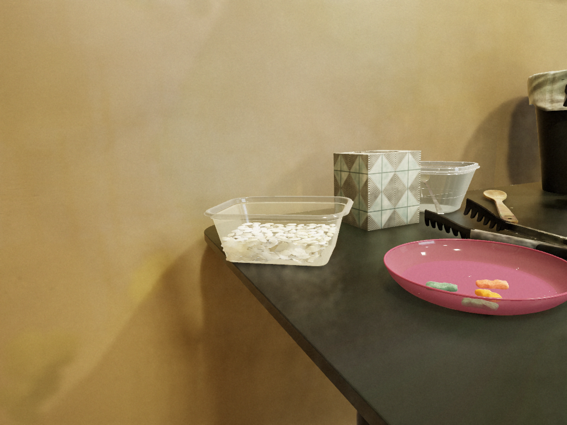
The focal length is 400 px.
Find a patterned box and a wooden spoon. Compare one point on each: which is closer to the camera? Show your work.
Patterned box: pixel (362, 173), depth ≈ 66.1 cm
Wooden spoon: pixel (500, 197), depth ≈ 86.2 cm
Compare the depths: 66.1 < 86.2
Closer: patterned box
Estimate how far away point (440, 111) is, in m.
0.96
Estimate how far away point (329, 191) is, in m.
0.88
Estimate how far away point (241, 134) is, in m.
0.78
